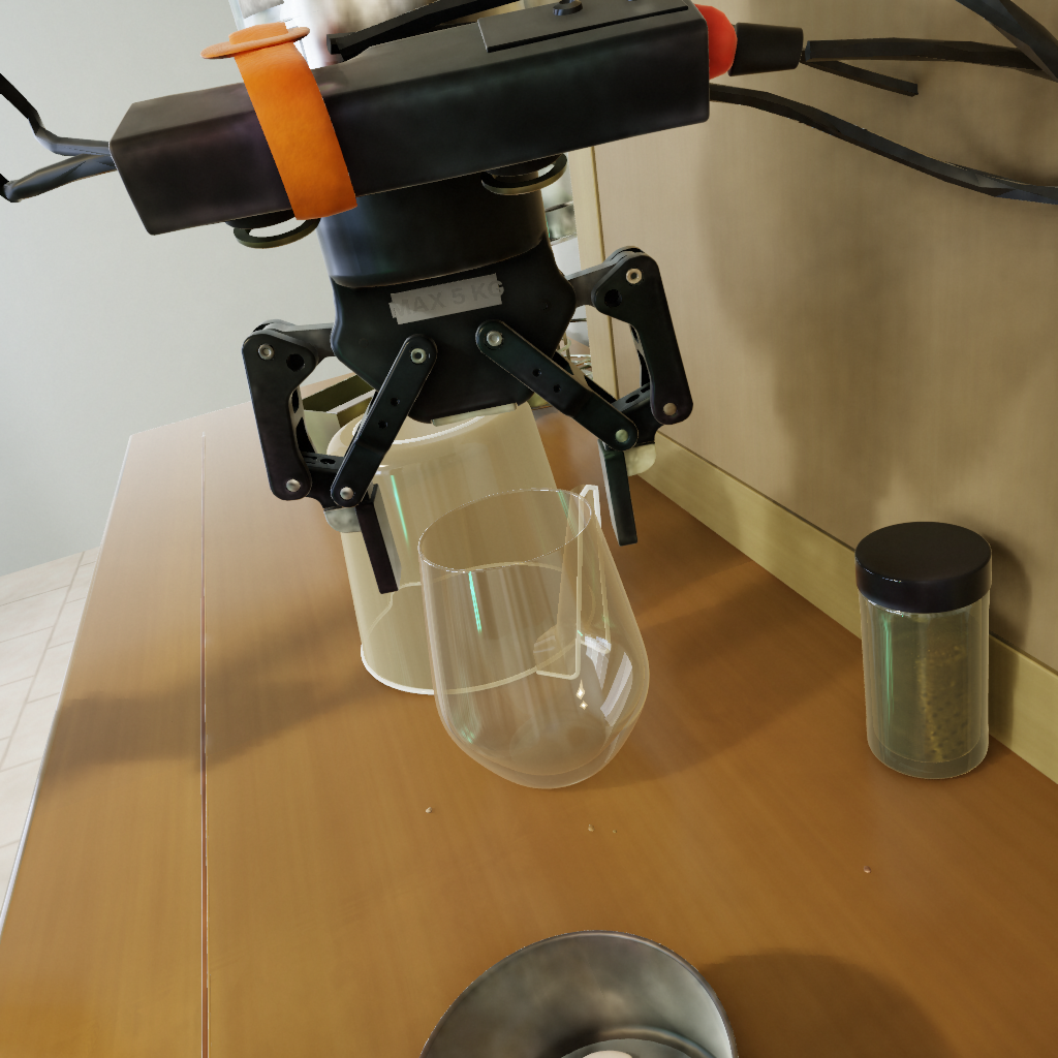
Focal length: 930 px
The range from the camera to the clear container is 33.5 cm.
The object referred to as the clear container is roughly 12.0 cm long.
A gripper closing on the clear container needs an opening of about 8.1 cm.
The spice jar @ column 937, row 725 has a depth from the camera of 33.1 cm.
